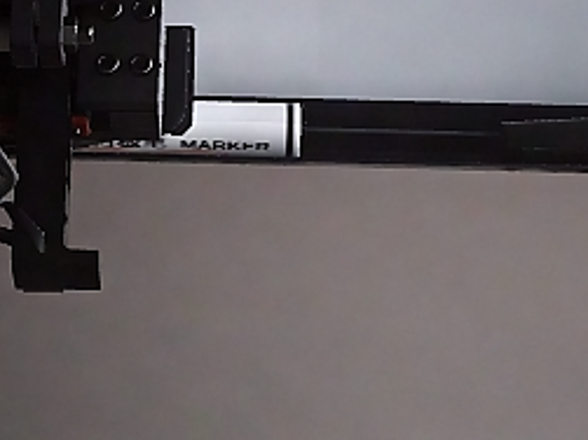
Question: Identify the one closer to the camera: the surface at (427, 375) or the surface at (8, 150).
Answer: the surface at (8, 150)

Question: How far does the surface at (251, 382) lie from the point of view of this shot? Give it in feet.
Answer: 5.8 feet

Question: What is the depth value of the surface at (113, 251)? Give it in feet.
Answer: 6.9 feet

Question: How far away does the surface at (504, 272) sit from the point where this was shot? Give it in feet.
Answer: 6.8 feet

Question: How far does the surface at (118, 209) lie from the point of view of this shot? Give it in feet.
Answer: 7.4 feet

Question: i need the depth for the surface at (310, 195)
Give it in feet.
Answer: 7.7 feet

